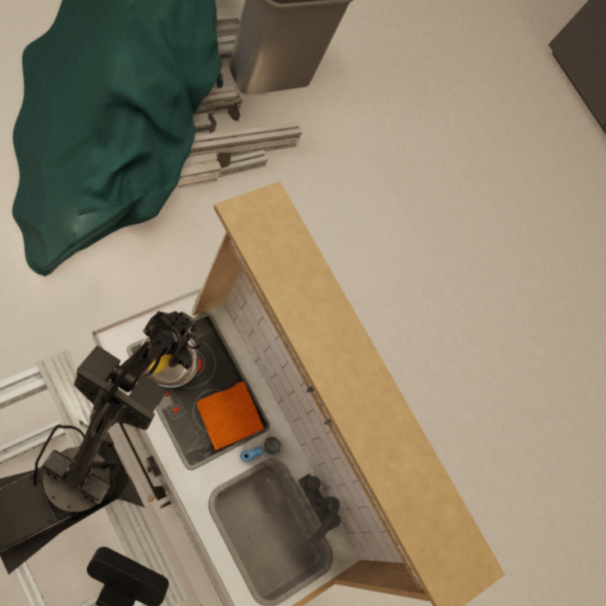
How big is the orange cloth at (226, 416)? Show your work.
Actual span ≈ 11.0 cm
Edges: (205, 426), (254, 404)
Span in pixels = sqrt((254 - 205)^2 + (426 - 404)^2) = 54 px
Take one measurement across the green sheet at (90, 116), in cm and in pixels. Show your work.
Actual span ≈ 54.3 cm
Edges: (18, 116), (193, 116)
Span in pixels = 193 - 18 = 175 px
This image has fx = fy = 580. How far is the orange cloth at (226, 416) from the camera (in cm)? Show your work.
Depth = focal length * actual span / span in pixels = 580 * 11.0 / 54 = 118.1 cm
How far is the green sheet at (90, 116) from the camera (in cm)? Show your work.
Depth = focal length * actual span / span in pixels = 580 * 54.3 / 175 = 180.0 cm
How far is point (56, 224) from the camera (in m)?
1.608
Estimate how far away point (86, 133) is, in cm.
170.3
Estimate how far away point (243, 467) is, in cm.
113.7
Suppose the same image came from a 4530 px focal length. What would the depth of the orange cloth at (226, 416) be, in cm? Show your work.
Depth = focal length * actual span / span in pixels = 4530 * 11.0 / 54 = 922.8 cm
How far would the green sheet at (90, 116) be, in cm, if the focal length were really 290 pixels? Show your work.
Depth = focal length * actual span / span in pixels = 290 * 54.3 / 175 = 90.0 cm
